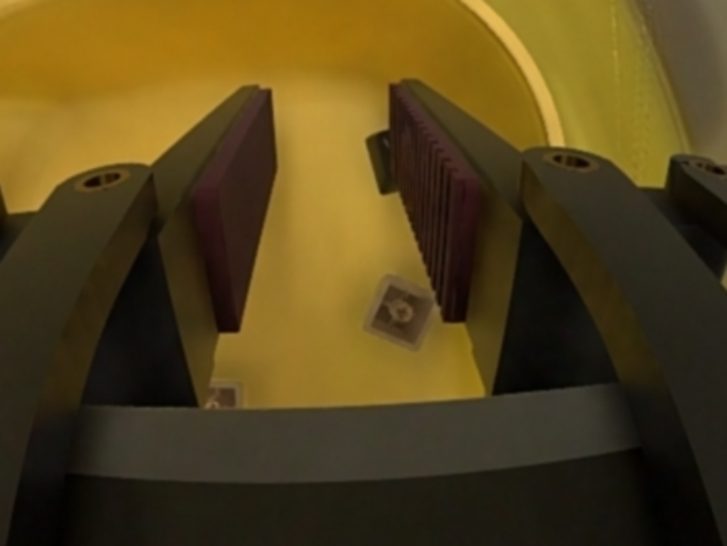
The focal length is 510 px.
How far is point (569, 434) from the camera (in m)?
0.02
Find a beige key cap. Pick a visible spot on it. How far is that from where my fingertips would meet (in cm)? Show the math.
Where the fingertips would meet: pixel (331, 128), depth: about 12.2 cm
Beige key cap: pixel (391, 310), depth: about 14.6 cm
Ahead = object depth - fingertip depth = 14.6 - 12.2 = 2.4 cm
Right of the fingertips: about 1.7 cm
Down from the fingertips: about 4.6 cm
Straight-line distance = sqrt(ahead^2 + right^2 + down^2) = sqrt(2.4^2 + 1.7^2 + 4.6^2) = 5.5 cm
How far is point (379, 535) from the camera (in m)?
0.02
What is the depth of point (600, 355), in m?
0.05
